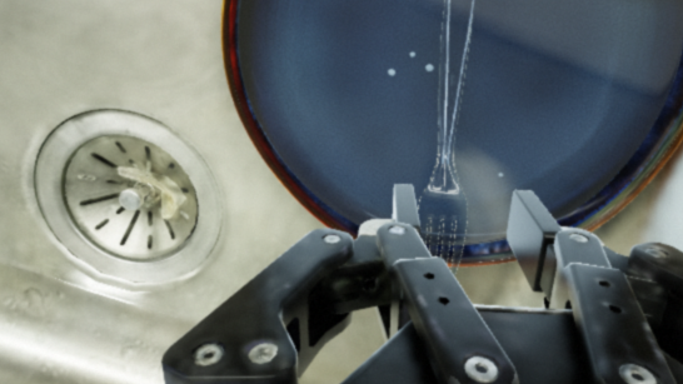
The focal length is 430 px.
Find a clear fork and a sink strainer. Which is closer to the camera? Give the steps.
Clear fork: pixel (448, 204), depth ≈ 21.5 cm
Sink strainer: pixel (145, 215), depth ≈ 29.1 cm
Compare the depths: 21.5 < 29.1
Closer to the camera: clear fork
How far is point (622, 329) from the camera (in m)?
0.081
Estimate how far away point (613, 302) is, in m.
0.089
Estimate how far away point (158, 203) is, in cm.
29.1
